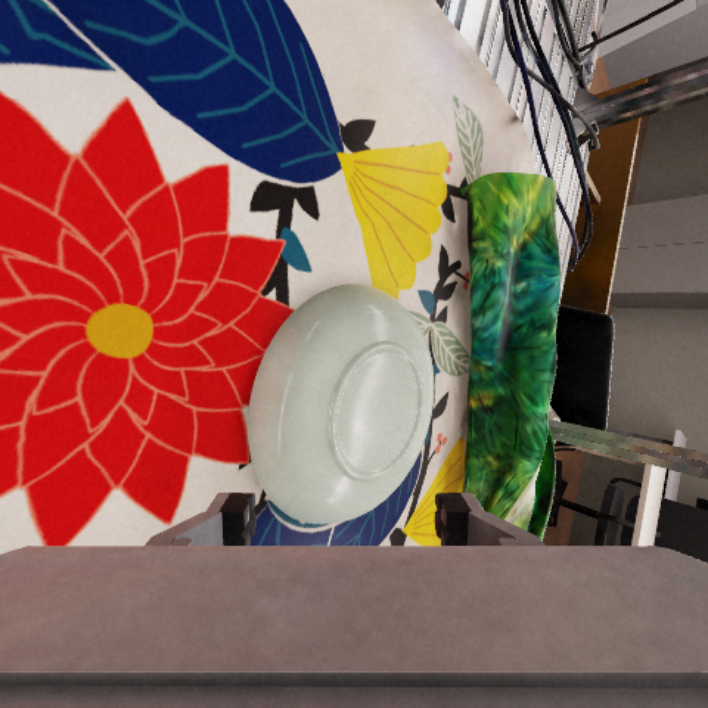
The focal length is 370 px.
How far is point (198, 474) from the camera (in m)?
0.223
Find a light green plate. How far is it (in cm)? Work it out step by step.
Location: (365, 438)
Edges: (340, 285), (340, 521)
Size in the image = 521 − 285 = 236 px
Physical size ≈ 17.7 cm
Depth = focal length × physical size ÷ size in the image = 370 × 17.7 ÷ 236 = 27.8 cm
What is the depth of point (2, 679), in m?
0.069
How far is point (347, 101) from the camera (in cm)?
27.1
